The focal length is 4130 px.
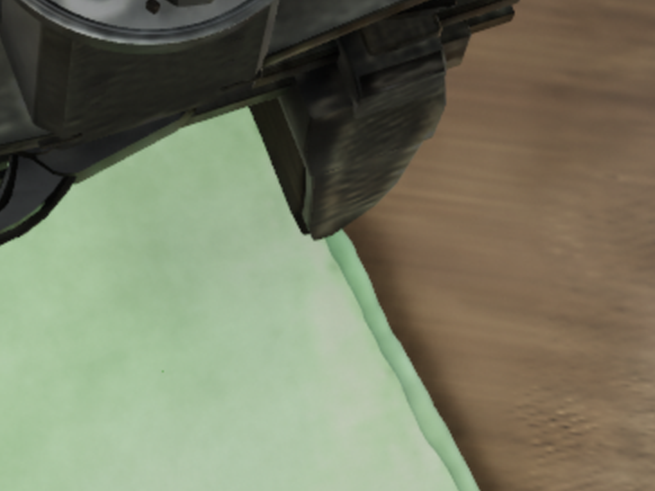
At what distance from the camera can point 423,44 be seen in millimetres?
493

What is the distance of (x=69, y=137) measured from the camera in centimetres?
47.0

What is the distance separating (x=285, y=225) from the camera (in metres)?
0.58

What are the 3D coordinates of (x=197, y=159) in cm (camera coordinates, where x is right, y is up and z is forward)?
(-1.8, 1.2, 58.5)

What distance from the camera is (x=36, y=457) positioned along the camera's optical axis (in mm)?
571

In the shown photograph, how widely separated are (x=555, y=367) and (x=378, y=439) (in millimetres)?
29

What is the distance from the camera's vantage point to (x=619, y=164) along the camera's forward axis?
0.60 m

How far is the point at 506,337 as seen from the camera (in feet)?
1.93

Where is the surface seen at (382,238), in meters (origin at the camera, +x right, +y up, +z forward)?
(0.008, 0.001, 0.592)

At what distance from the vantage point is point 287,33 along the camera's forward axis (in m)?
0.48

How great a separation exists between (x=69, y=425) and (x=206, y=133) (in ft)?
0.15

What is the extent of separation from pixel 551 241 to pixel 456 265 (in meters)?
0.01

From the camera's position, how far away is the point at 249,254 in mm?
581

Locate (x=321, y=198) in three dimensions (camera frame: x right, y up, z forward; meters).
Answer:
(-0.001, 0.006, 0.518)

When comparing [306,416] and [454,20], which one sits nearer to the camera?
[454,20]

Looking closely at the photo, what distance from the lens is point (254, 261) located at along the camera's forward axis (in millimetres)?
581

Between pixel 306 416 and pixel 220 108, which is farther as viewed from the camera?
pixel 306 416

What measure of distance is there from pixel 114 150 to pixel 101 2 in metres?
0.05

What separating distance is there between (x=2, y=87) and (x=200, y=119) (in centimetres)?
3.5

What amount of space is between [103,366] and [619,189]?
0.08 m
